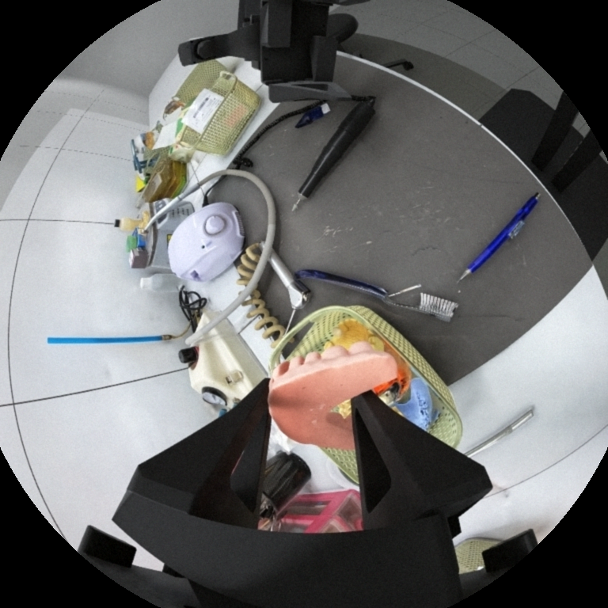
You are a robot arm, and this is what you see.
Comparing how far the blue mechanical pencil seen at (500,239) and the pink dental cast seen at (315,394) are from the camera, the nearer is the pink dental cast.
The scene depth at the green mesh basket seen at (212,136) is 323 millimetres.
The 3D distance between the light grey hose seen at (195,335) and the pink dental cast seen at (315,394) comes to 274 millimetres.
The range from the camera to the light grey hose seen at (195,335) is 307 millimetres.
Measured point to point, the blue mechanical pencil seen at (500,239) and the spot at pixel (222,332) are 400 millimetres apart.
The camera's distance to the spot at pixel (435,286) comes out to 209 millimetres.
